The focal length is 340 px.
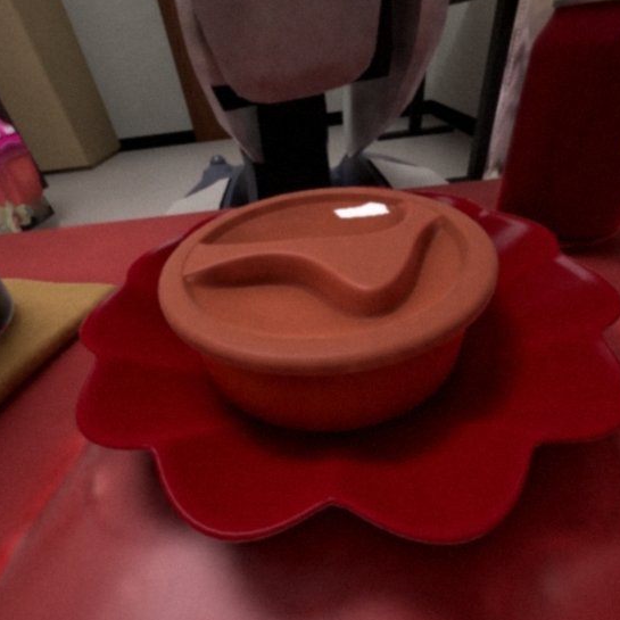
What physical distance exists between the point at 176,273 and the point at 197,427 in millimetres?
56

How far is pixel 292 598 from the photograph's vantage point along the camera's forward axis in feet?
0.288

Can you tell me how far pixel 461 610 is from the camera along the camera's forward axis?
0.274 ft

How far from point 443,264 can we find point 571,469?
0.074 meters

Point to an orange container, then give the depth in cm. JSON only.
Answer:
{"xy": [280, 298], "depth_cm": 13.0}

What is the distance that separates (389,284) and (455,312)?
2.3 centimetres

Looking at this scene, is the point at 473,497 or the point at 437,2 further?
the point at 437,2

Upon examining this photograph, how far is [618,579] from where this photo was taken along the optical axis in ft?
0.279

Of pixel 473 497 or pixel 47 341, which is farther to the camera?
pixel 47 341

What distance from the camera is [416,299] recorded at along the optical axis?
4.50 inches

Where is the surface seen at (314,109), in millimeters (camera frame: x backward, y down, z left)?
(-631, -377, -7)

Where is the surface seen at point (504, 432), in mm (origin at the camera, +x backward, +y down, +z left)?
(-87, 31, -49)

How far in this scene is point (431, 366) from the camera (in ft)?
0.358

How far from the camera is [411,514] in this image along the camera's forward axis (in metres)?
0.074

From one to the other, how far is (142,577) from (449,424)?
0.096 meters

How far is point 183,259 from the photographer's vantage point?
13.5cm

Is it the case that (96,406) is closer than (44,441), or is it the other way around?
(96,406)

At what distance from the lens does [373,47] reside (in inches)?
11.13
